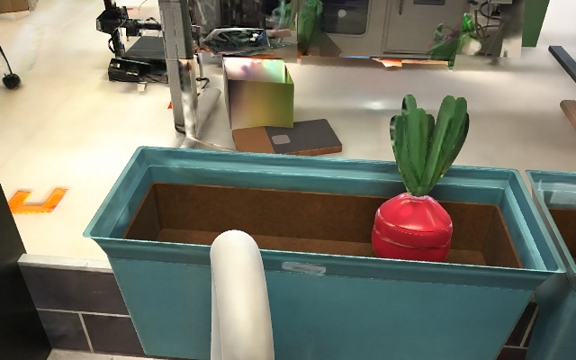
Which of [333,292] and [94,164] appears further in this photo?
[94,164]

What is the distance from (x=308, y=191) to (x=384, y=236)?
70mm

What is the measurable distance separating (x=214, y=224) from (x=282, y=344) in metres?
0.100

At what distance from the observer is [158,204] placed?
15.14 inches

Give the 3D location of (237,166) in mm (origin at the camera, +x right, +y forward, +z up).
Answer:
(-36, 372, 10)

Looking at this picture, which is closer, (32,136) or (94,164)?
(94,164)

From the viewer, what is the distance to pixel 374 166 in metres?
0.363

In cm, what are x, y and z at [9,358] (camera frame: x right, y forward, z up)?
(-19.6, 37.1, -12.6)

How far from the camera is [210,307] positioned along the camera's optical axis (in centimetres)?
32.9

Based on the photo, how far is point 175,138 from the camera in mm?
1806

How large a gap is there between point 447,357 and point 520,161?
151.7 centimetres

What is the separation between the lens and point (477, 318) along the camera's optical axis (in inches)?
12.27

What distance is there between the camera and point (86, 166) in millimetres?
1662

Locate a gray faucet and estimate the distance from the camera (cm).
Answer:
(248, 319), 19.5 cm

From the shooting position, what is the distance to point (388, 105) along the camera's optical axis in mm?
2008

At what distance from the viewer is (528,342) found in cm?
37.5

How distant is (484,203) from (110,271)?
0.867ft

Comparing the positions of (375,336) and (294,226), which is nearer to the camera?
(375,336)

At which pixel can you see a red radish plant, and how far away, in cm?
(405, 230), 31.6 cm
